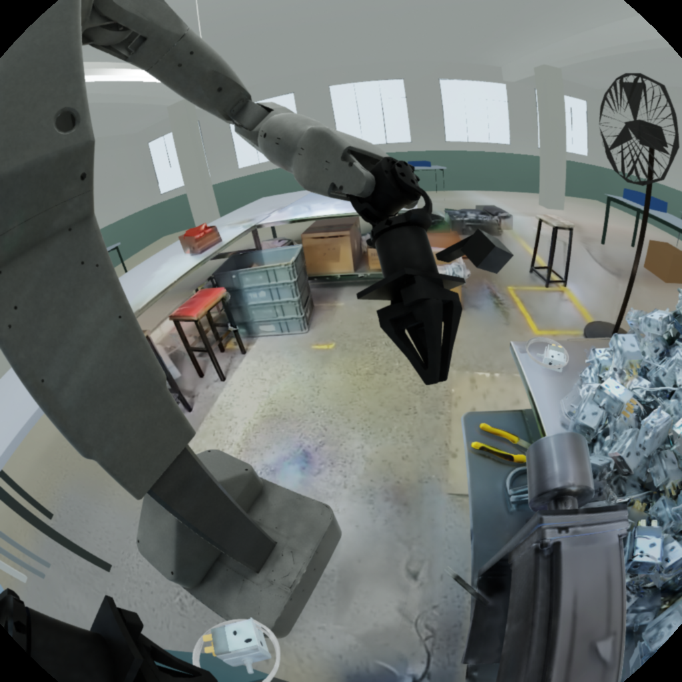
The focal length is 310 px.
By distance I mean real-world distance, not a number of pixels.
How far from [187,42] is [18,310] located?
49.2 cm

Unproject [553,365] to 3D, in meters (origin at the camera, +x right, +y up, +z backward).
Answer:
(0.348, -0.041, -0.416)

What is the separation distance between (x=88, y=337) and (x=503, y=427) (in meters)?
0.629

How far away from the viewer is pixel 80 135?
17.9 centimetres

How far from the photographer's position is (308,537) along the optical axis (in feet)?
2.616

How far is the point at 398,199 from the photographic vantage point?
0.965ft

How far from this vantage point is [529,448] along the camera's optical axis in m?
0.250

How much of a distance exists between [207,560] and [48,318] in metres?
0.844

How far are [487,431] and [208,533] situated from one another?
59.6cm

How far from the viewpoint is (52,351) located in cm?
24.3

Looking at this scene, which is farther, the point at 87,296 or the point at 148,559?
the point at 148,559

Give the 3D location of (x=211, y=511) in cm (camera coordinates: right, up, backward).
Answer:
(-27.3, -35.9, -53.5)

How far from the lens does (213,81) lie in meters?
0.392

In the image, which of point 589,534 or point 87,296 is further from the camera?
point 87,296

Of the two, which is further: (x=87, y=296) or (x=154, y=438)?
(x=154, y=438)

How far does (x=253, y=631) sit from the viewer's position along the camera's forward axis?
0.538 ft

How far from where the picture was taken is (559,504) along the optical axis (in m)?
0.190
